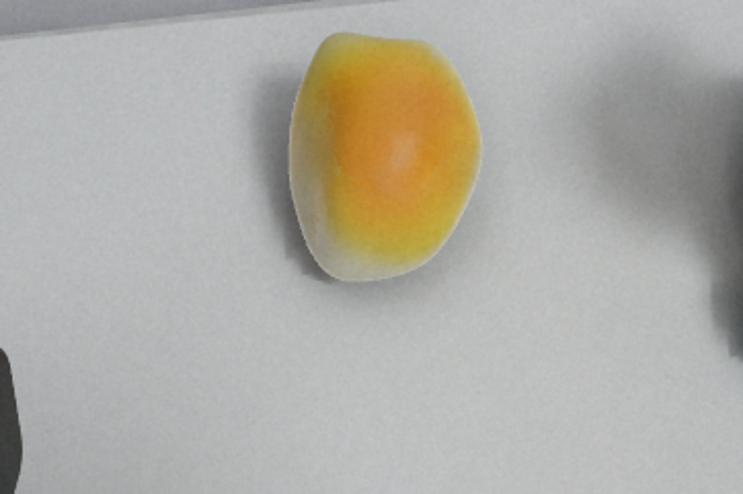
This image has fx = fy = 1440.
How long is a straight line from the fingertips to the surface at (542, 365), in m? Tell me briefly.
About 0.28 m from the surface at (542, 365).
